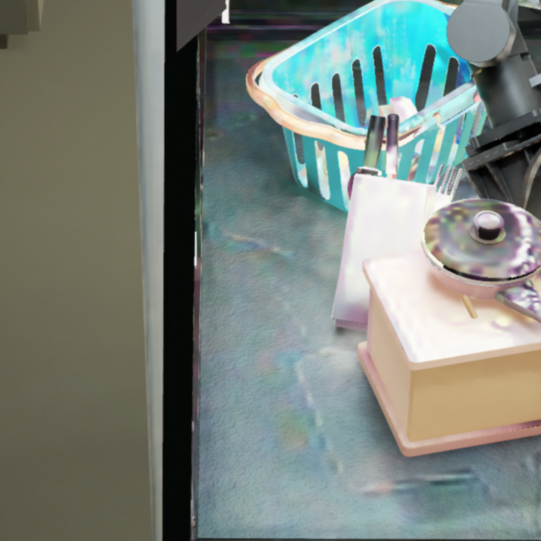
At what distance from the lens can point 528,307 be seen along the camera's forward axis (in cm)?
196.1

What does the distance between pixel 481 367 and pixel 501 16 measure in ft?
1.044

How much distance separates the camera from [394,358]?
2.018 meters

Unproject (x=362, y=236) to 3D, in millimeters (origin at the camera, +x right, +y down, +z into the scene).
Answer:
(85, -31, 2116)

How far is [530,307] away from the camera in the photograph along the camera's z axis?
1960mm

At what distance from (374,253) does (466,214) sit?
0.122m

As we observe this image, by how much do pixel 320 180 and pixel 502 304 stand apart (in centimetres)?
40.4

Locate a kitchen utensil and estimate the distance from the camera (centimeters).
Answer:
(377, 121), 211.6 centimeters

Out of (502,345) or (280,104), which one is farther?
(280,104)

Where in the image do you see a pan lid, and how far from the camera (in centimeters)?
(523, 242), 199.7 centimeters

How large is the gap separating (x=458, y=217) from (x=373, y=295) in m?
0.107

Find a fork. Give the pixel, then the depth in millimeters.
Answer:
(445, 200), 2192 millimeters

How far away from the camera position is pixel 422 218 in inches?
82.81

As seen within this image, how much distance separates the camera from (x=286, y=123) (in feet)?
7.228

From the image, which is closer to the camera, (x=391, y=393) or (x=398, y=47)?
(x=391, y=393)

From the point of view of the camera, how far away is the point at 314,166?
2.279 m

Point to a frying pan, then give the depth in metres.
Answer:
(527, 303), 1.965 metres

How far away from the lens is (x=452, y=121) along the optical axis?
228.1cm

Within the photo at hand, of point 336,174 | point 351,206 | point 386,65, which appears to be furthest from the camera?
point 386,65

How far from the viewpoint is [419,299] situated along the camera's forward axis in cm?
201.0

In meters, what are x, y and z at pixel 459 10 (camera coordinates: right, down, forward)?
(0.169, -0.232, 2.052)
